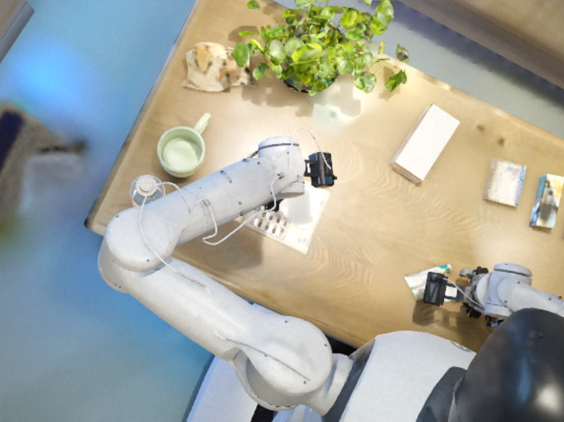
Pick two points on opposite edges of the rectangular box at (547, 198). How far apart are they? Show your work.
Real size ~ 12.8 cm
Edges: (540, 229), (553, 174)
Apparent size = sqrt((553 - 540)**2 + (229 - 174)**2) = 57 px
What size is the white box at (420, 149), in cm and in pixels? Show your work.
Real size ~ 17.0 cm
Edges: (403, 175), (445, 112)
Apparent size = sqrt((445 - 403)**2 + (175 - 112)**2) = 76 px
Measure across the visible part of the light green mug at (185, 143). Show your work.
Real size ~ 9.9 cm
Edges: (159, 139), (205, 147)
Apparent size = sqrt((205 - 159)**2 + (147 - 139)**2) = 47 px
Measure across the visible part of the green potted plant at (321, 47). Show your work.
Real size ~ 31.1 cm
Edges: (233, 47), (384, 47)
Apparent size = 384 - 233 = 151 px
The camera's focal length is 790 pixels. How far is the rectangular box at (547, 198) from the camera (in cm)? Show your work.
Depth = focal length * real size / apparent size = 790 * 12.8 / 57 = 177.4 cm
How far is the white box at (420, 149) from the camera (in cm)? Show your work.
Depth = focal length * real size / apparent size = 790 * 17.0 / 76 = 176.7 cm
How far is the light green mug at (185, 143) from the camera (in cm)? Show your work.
Depth = focal length * real size / apparent size = 790 * 9.9 / 47 = 166.4 cm
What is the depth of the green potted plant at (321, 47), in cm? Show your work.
Depth = focal length * real size / apparent size = 790 * 31.1 / 151 = 162.7 cm
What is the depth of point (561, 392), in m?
0.83
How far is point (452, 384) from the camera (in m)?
1.11
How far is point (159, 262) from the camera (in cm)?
115.3
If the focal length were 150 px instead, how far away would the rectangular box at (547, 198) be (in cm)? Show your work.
Depth = focal length * real size / apparent size = 150 * 12.8 / 57 = 33.7 cm
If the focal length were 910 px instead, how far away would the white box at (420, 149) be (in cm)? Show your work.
Depth = focal length * real size / apparent size = 910 * 17.0 / 76 = 203.6 cm
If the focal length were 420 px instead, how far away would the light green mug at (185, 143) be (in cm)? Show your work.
Depth = focal length * real size / apparent size = 420 * 9.9 / 47 = 88.5 cm
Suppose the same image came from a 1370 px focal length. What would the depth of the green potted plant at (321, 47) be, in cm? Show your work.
Depth = focal length * real size / apparent size = 1370 * 31.1 / 151 = 282.2 cm
